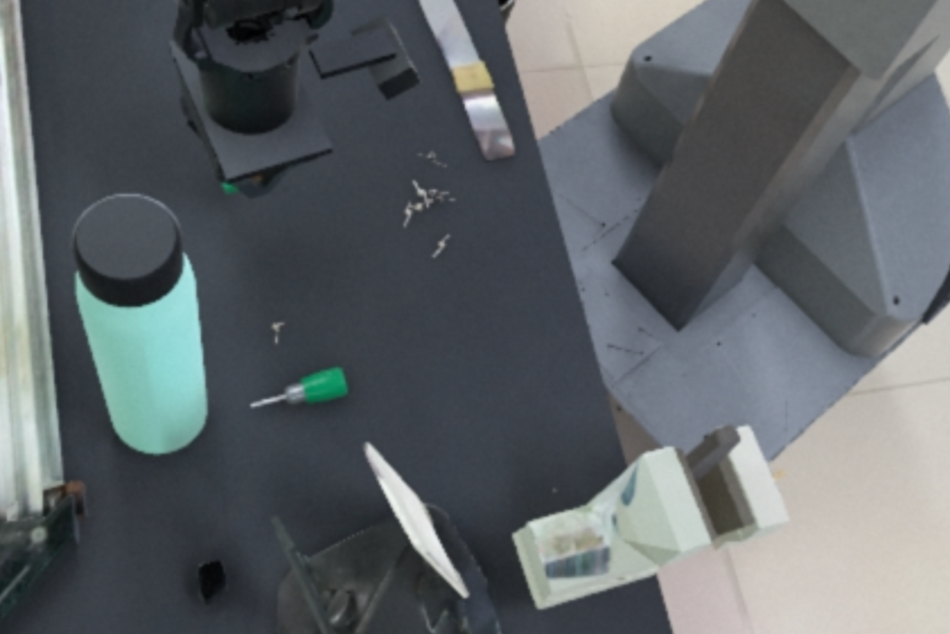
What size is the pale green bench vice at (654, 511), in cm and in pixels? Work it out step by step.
True span: about 15.8 cm
Endpoints: (519, 559), (769, 471)
Apparent span = sqrt((769 - 519)^2 + (559 - 471)^2) = 265 px
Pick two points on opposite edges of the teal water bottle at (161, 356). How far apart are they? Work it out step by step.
True span: about 5.7 cm
Endpoints: (97, 367), (202, 349)
Apparent span = sqrt((202 - 97)^2 + (367 - 349)^2) = 107 px
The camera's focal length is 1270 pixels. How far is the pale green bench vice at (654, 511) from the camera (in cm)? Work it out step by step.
Distance = focal length * true span / apparent span = 1270 * 15.8 / 265 = 75.7 cm
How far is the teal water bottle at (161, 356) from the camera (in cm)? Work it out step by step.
Distance = focal length * true span / apparent span = 1270 * 5.7 / 107 = 67.7 cm
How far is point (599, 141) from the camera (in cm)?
166.5
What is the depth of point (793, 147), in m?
1.208
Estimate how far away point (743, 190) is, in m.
1.303
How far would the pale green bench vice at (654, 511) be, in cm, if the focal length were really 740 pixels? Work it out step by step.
Distance = focal length * true span / apparent span = 740 * 15.8 / 265 = 44.1 cm
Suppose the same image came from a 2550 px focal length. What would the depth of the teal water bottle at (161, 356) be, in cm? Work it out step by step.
Distance = focal length * true span / apparent span = 2550 * 5.7 / 107 = 135.8 cm
